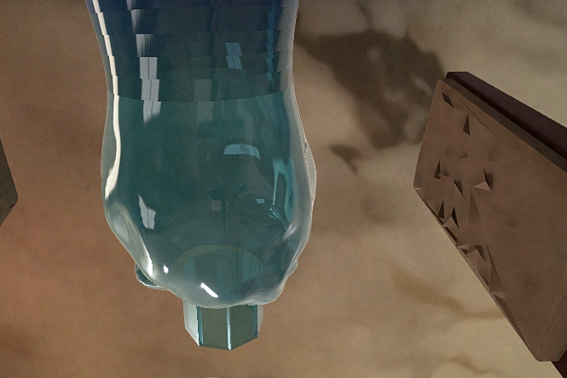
**My fingers vs the blue dish soap bottle at (233, 136): how far apart, left to right? Reply in plain English.**
Should be 3 millimetres right.

**Would the hand remain short of the blue dish soap bottle at (233, 136) following a 20 millimetres forward move along its axis?**
no

